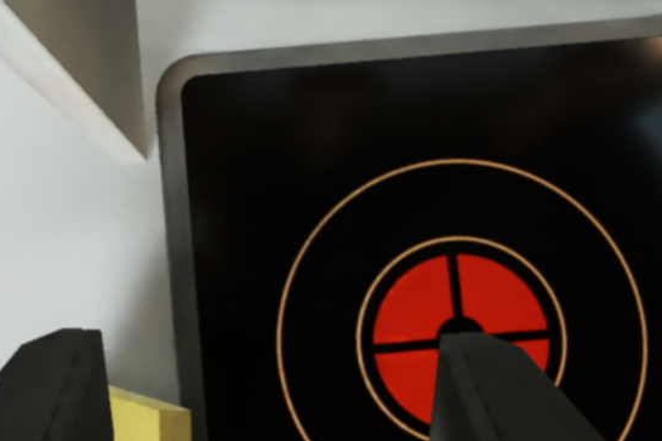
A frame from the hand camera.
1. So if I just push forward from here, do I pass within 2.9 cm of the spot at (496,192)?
no
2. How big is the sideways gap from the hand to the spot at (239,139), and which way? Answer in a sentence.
I'd say 1.0 cm to the left.
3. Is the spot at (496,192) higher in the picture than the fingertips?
Yes.
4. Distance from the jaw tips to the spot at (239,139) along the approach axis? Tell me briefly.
Approximately 12.4 cm.
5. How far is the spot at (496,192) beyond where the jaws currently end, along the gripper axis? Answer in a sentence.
I'd say 11.6 cm.
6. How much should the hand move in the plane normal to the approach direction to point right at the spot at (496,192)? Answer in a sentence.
Go 6.6 cm to the right and 2.1 cm down.
